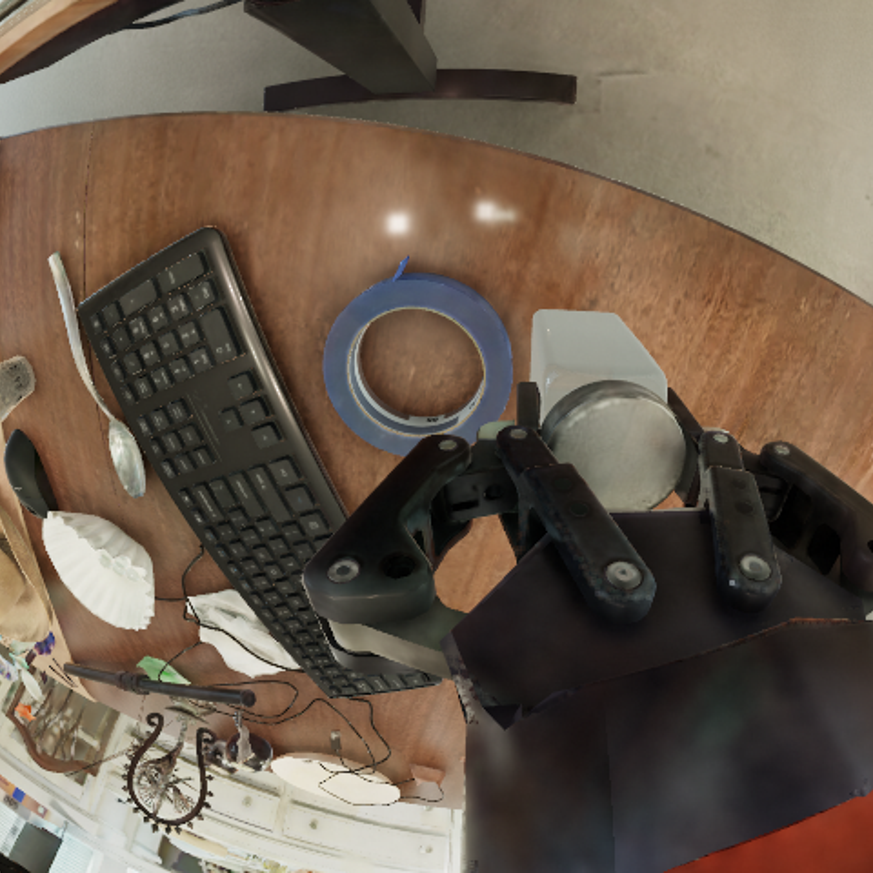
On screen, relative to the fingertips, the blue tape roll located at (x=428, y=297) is higher.
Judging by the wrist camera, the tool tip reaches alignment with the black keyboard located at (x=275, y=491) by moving down.
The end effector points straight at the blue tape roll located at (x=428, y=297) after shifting 74 mm left and 22 mm up.
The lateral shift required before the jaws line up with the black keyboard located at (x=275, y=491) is 196 mm left.
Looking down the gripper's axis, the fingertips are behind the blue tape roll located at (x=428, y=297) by 87 mm.
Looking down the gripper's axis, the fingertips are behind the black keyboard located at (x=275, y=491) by 91 mm.
